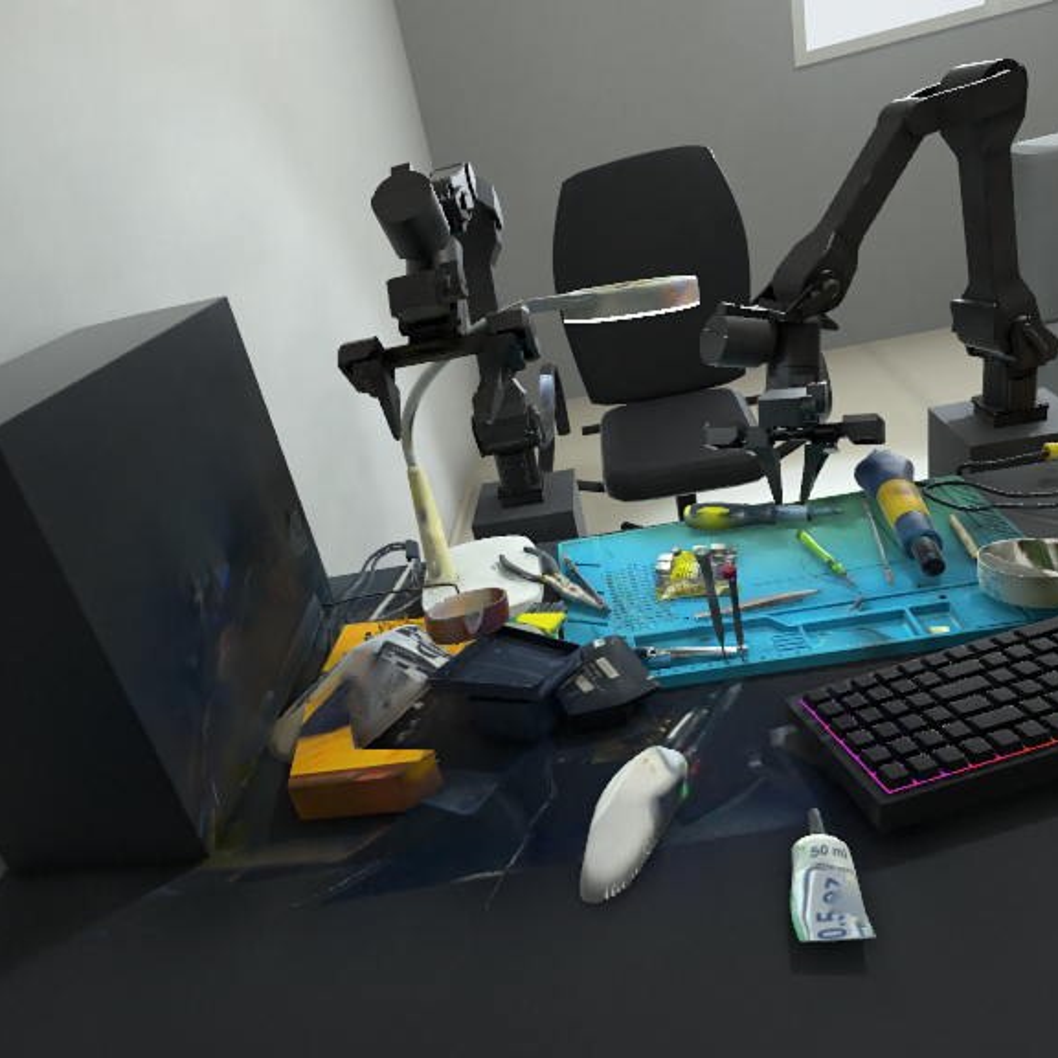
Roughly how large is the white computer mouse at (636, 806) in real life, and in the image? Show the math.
True size ≈ 12.9 cm
Edge pixels: (584, 901), (668, 749)
Size in pixels = √((668 - 584)² + (901 - 749)²) = 174 px
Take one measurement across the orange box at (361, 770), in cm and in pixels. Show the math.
True size ≈ 13.0 cm
Edge pixels: (294, 755), (438, 789)
Size in pixels = √((438 - 294)² + (789 - 755)²) = 148 px
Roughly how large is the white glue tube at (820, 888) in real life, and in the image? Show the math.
True size ≈ 6.7 cm
Edge pixels: (805, 837), (837, 940)
Size in pixels = √((837 - 805)² + (940 - 837)²) = 108 px
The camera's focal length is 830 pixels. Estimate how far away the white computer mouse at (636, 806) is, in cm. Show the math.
Depth = focal length × true size / size in pixels = 830 × 12.9 / 174 = 61.5 cm
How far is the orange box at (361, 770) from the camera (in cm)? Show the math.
Depth = focal length × true size / size in pixels = 830 × 13.0 / 148 = 72.9 cm
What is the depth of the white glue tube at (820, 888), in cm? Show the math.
Depth = focal length × true size / size in pixels = 830 × 6.7 / 108 = 51.5 cm
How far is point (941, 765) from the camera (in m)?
0.54
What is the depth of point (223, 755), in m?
0.73
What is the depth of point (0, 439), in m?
0.53
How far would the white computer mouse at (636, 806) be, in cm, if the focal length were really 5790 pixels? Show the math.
Depth = focal length × true size / size in pixels = 5790 × 12.9 / 174 = 429.3 cm
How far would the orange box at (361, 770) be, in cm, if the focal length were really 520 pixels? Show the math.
Depth = focal length × true size / size in pixels = 520 × 13.0 / 148 = 45.7 cm
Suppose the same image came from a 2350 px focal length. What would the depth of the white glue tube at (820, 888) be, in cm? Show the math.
Depth = focal length × true size / size in pixels = 2350 × 6.7 / 108 = 145.8 cm
